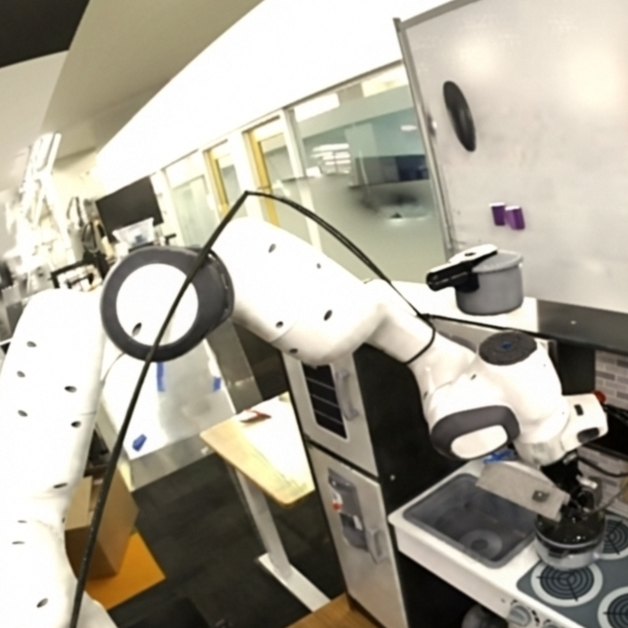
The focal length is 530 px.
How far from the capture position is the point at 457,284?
2.708ft

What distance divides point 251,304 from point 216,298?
0.061 m

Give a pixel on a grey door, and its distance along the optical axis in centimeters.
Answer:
[361,546], 109.7 centimeters

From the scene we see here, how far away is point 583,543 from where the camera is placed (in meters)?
0.684

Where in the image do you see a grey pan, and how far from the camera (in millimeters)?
(471,293), 834 millimeters

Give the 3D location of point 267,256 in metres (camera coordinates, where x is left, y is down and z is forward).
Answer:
(0.045, -0.056, 0.513)

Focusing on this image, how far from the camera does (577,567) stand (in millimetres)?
699

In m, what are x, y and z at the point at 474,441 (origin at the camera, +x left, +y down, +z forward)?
(-0.191, 0.148, 0.597)

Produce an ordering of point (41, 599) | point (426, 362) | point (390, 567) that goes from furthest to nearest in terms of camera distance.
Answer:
1. point (390, 567)
2. point (426, 362)
3. point (41, 599)

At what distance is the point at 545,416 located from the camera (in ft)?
1.927

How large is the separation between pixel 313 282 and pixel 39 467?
0.322 metres

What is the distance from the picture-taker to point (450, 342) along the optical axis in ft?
2.279

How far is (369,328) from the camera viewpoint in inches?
22.41

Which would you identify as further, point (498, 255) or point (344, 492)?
point (344, 492)

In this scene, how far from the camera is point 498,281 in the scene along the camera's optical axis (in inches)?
31.93

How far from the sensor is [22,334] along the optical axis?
45.7 centimetres

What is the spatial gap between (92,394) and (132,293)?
13.2 centimetres

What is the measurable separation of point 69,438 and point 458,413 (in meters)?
0.426
